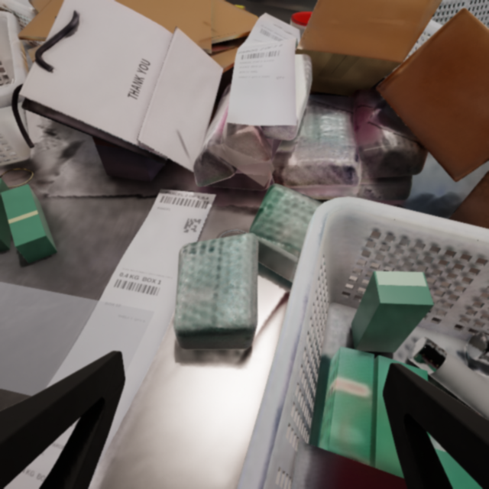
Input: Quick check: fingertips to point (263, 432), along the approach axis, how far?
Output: roughly 3.2 cm
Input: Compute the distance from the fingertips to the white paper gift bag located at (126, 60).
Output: roughly 41.0 cm
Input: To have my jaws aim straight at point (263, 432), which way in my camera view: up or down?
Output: down
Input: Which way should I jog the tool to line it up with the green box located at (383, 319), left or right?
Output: right
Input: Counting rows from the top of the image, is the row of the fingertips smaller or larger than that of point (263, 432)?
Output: smaller
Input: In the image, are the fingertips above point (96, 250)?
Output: no
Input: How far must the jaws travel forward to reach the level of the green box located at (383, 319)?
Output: roughly 12.9 cm
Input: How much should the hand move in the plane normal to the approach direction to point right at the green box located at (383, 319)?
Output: right by 10.0 cm, down by 6.8 cm
